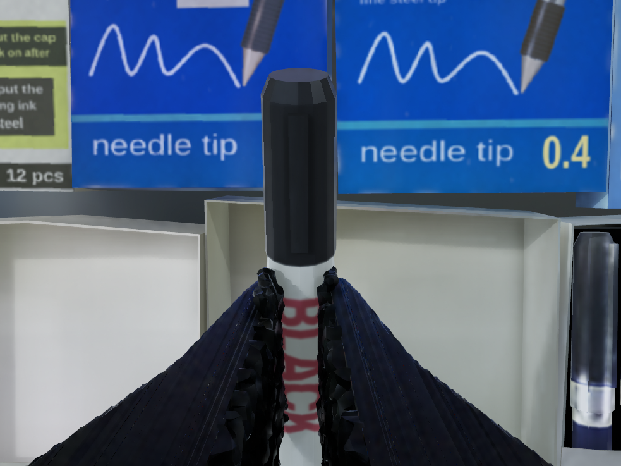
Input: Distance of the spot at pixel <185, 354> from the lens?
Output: 2.5 inches
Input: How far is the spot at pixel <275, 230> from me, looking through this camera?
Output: 3.2 inches
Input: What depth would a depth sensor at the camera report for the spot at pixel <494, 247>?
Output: 7.8 inches
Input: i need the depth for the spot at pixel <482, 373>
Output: 7.9 inches
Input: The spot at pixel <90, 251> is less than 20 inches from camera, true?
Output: yes
